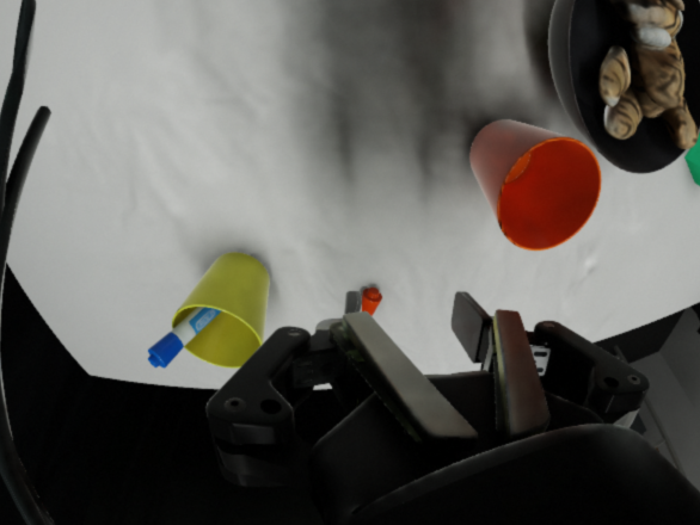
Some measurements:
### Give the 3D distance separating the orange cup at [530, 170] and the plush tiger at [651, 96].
120 mm.

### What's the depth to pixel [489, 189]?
186 mm.

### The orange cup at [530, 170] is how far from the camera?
234 mm.

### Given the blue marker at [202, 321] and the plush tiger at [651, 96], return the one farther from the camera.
The blue marker.

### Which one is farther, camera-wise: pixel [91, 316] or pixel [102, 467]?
Pixel [102, 467].

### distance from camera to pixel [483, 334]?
133 mm.

